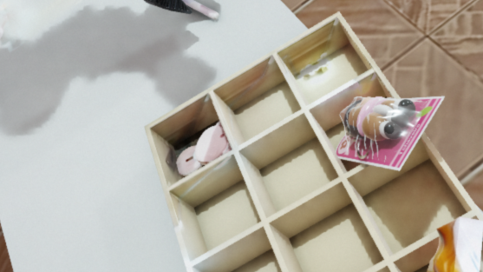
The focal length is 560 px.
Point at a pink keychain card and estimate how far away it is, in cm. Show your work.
Pixel: (389, 123)
Endpoints: (385, 168), (393, 98)
Size in pixels = sqrt((393 - 385)**2 + (168 - 98)**2) = 70 px
Actual size ~ 5.1 cm
Depth = focal length * actual size / size in pixels = 560 * 5.1 / 70 = 40.8 cm
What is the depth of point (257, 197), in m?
0.46
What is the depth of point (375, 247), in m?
0.45
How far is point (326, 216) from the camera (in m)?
0.48
